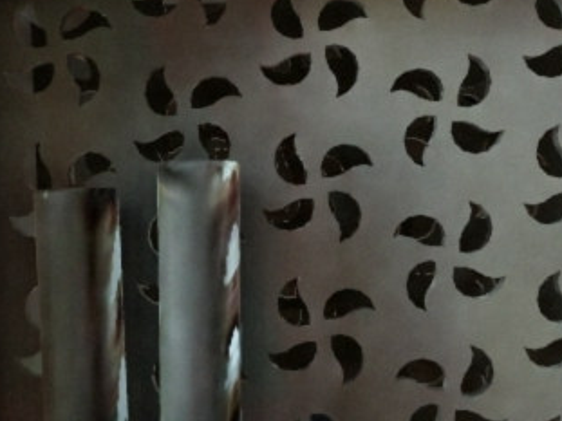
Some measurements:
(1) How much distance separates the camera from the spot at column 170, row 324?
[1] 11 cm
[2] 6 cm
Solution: [1] 11 cm
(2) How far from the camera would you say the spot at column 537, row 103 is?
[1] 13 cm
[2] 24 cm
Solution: [1] 13 cm
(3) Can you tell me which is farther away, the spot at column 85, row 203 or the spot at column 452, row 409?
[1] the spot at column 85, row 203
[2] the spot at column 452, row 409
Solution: [2] the spot at column 452, row 409
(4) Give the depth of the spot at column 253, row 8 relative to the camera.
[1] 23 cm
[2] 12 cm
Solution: [2] 12 cm
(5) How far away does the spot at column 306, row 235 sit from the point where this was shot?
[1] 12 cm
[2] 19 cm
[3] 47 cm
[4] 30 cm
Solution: [1] 12 cm
